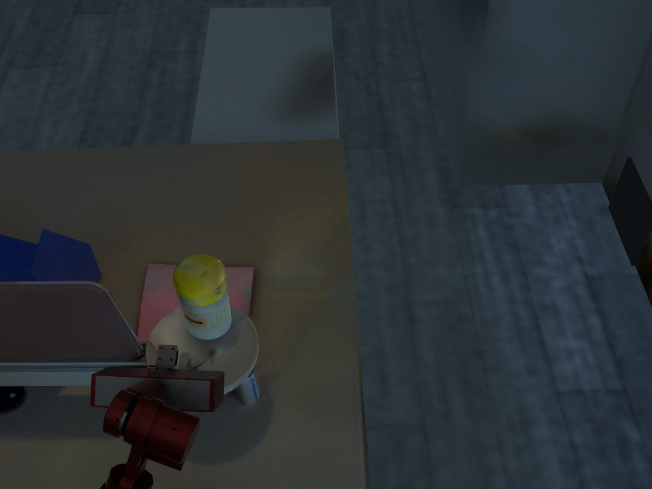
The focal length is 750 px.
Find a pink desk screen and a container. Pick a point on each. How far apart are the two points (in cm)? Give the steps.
Pink desk screen: at (28, 320), depth ≈ 114.9 cm
Container: at (210, 320), depth ≈ 118.6 cm
Offset across the image ≈ 27.2 cm
Depth offset = 118.6 − 114.9 = 3.7 cm
Straight-line distance = √(offset across the image² + depth offset²) = √(27.2² + 3.7²) = 27.5 cm
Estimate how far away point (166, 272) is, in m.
1.50
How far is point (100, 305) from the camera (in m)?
1.12
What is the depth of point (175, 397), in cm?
97.9
